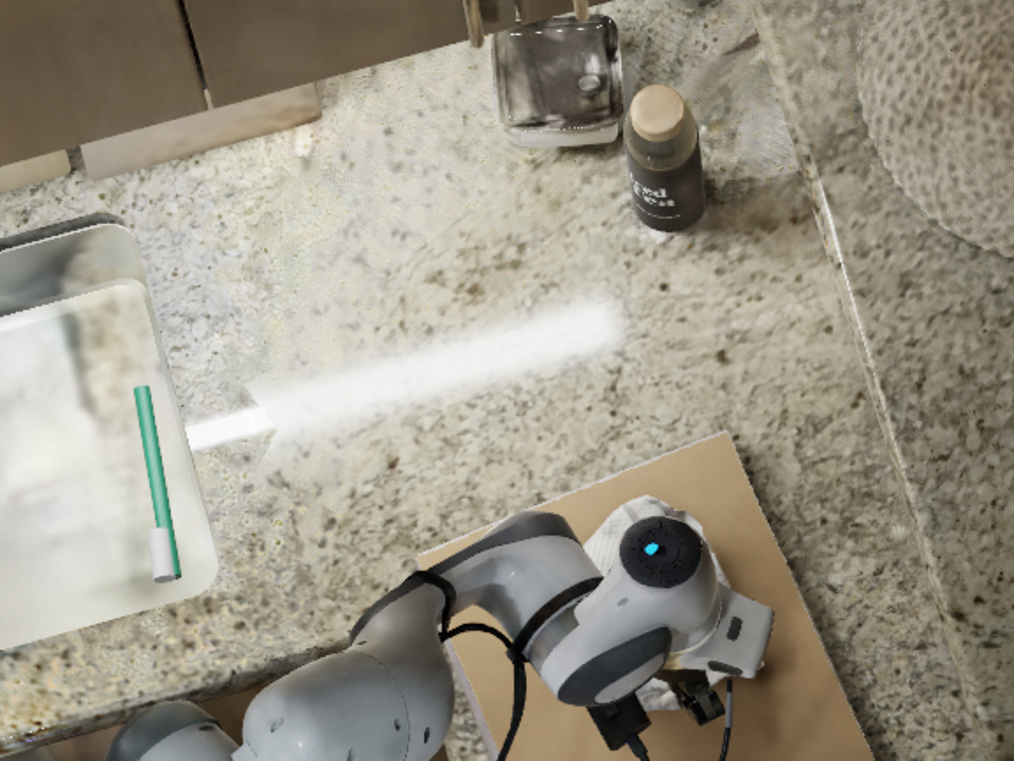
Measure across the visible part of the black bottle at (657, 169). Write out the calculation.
Physical span ≈ 7.0 cm
Edges: (628, 173), (702, 163)
Span in pixels = √((702 − 628)² + (173 − 163)²) = 75 px
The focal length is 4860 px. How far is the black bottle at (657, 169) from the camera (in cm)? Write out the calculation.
Depth = focal length × physical span ÷ span in pixels = 4860 × 7.0 ÷ 75 = 453.6 cm
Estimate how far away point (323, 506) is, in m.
4.613
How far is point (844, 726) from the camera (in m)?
4.482
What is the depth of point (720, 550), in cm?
454.4
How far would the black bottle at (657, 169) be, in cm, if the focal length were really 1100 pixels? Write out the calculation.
Depth = focal length × physical span ÷ span in pixels = 1100 × 7.0 ÷ 75 = 102.7 cm
